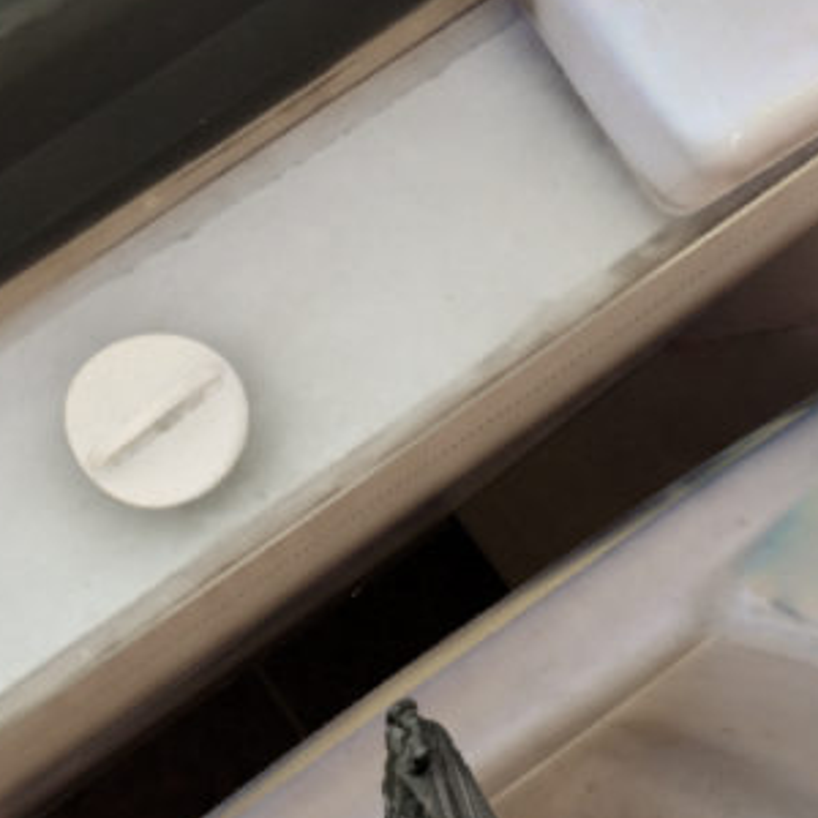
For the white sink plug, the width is three centimetres.
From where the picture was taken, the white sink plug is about nineteen centimetres away.
